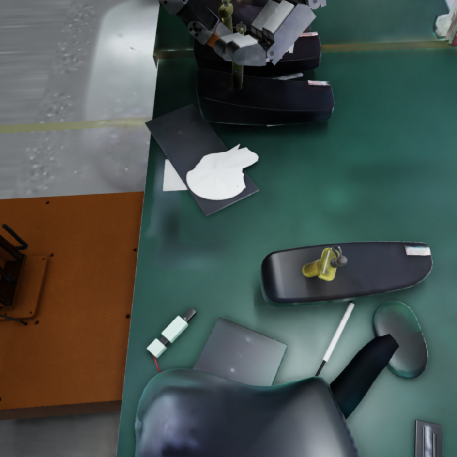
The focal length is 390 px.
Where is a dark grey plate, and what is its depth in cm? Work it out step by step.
Position in the image: (237, 352)
Opposite edges: (205, 342), (277, 372)
Size in the image = √((277 − 205)² + (372 − 342)²) = 78 px
Actual size ≈ 8.2 cm
Depth = focal length × actual size / size in the image = 390 × 8.2 / 78 = 41.0 cm
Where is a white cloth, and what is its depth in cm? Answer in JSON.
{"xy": [225, 176], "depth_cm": 52.6}
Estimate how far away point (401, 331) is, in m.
0.425
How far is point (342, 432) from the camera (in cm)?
35.1
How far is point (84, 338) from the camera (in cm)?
92.7
